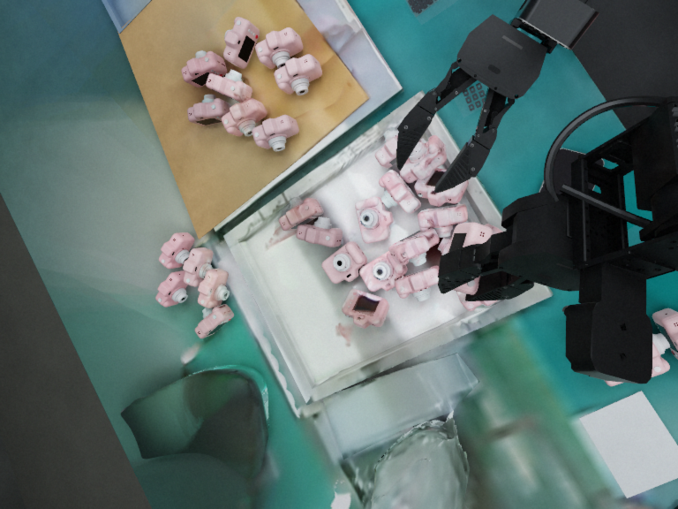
camera-to-whitish-grey rectangular slab at x=372, y=63 distance (cm)	74.6
point x=496, y=280 distance from viewpoint (cm)	43.4
the white card at x=640, y=462 depth from viewpoint (cm)	66.6
camera depth of point x=326, y=356 (cm)	83.5
